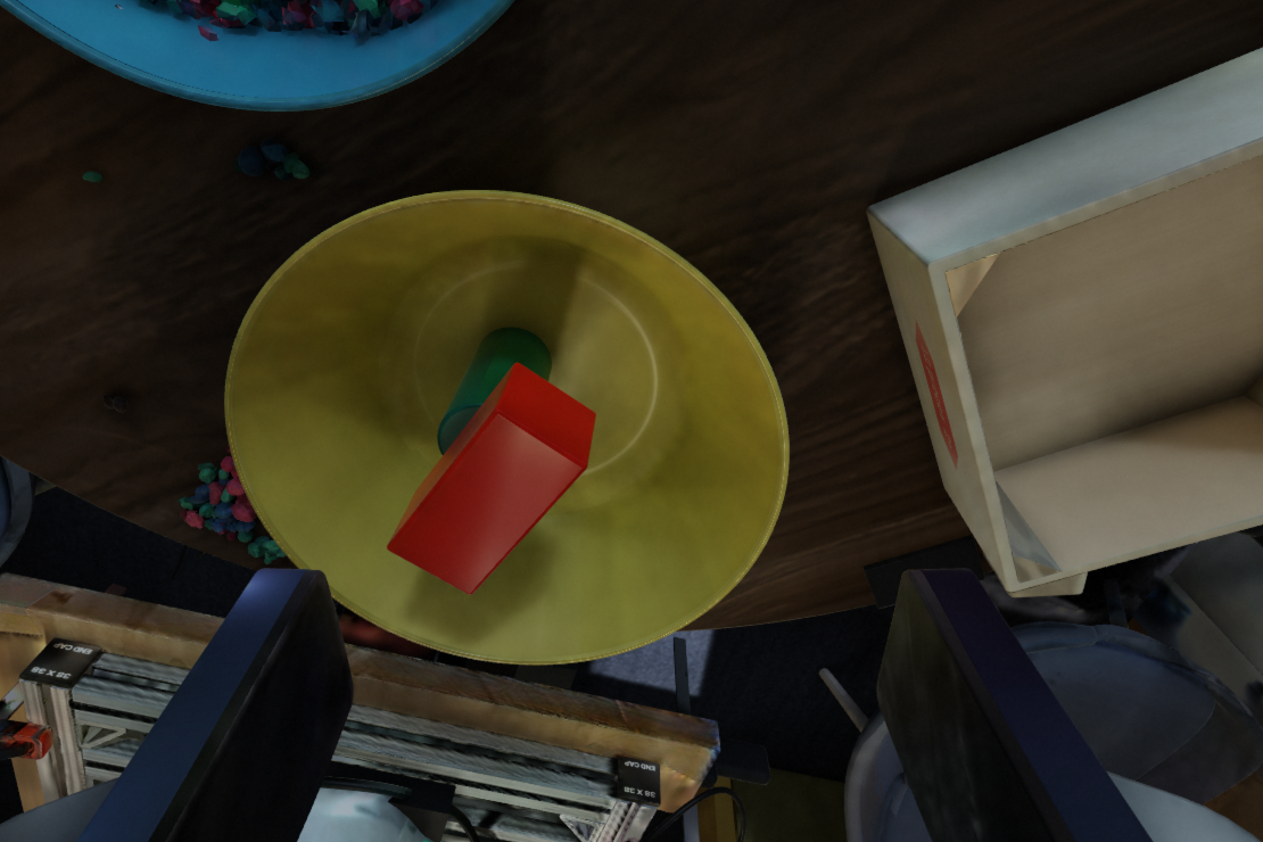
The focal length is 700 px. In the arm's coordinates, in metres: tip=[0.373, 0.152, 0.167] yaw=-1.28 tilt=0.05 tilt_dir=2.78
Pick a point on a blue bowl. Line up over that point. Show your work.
Blue bowl: pixel (89, 33)
Going straight down, the gripper lands at: (637, 256)
Error right in the image: about -0.131 m
Error up in the image: about 0.060 m
Image right, in the arm's axes = (cos(yaw), sin(yaw)) = (cos(-1.28), sin(-1.28)) = (0.287, -0.958)
Image up, in the arm's axes = (-sin(yaw), cos(yaw)) = (0.958, 0.287)
Move = error right * image right + error up * image up = -0.131 * (0.287, -0.958) + 0.060 * (0.958, 0.287) = (0.020, 0.143) m
Goal = tip + move = (0.373, 0.152) + (0.020, 0.143) = (0.393, 0.295) m
Length of the move = sqrt(0.020^2 + 0.143^2) = 0.144 m
Lined up to begin with (within 0.02 m)? 0.144 >= 0.02, so no
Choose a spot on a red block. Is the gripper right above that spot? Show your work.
Red block: pixel (488, 500)
Going straight down, the gripper lands at: (637, 256)
Error right in the image: about -0.039 m
Error up in the image: about -0.052 m
Image right, in the arm's axes = (cos(yaw), sin(yaw)) = (cos(-1.28), sin(-1.28)) = (0.287, -0.958)
Image up, in the arm's axes = (-sin(yaw), cos(yaw)) = (0.958, 0.287)
Move = error right * image right + error up * image up = -0.039 * (0.287, -0.958) + (-0.052) * (0.958, 0.287) = (-0.061, 0.022) m
Goal = tip + move = (0.373, 0.152) + (-0.061, 0.022) = (0.312, 0.174) m
Length of the move = sqrt((-0.061)^2 + 0.022^2) = 0.065 m
Lined up (within 0.02 m)? 0.065 >= 0.02, so no
